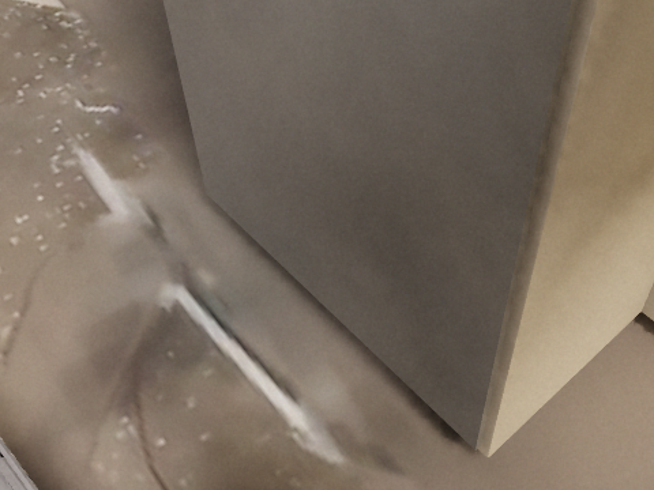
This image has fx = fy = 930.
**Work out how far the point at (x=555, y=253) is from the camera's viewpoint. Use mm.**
727 millimetres from the camera.

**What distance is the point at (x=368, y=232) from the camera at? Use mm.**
Around 883 millimetres.

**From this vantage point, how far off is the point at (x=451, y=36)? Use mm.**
Somewhere near 604 millimetres.

